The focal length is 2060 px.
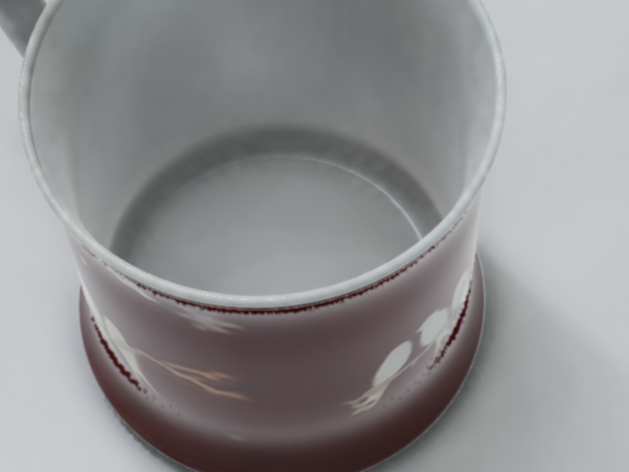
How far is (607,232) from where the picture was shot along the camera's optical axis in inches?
18.78

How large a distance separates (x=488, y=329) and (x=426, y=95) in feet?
0.20

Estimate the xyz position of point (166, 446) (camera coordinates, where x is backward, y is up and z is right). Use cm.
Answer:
(-44.8, -4.6, -3.2)

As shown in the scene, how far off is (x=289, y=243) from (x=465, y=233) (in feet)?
0.26

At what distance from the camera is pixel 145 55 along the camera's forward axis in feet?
1.43

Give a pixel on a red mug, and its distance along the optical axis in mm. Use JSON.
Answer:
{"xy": [314, 187], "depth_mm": 477}

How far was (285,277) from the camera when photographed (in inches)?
18.35

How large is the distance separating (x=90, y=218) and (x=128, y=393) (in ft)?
0.13

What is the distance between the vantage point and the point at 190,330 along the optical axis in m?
0.39

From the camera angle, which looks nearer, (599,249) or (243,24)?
(243,24)

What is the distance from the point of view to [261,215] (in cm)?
47.4

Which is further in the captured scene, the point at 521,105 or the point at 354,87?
the point at 521,105

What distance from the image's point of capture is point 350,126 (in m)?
0.47

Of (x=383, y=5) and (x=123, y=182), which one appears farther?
(x=123, y=182)

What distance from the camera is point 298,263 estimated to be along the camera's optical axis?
0.47 metres

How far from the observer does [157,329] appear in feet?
1.30

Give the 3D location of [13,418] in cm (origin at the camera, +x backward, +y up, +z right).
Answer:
(-45.9, -4.1, -6.7)

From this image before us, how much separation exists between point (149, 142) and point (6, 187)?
4.6 cm
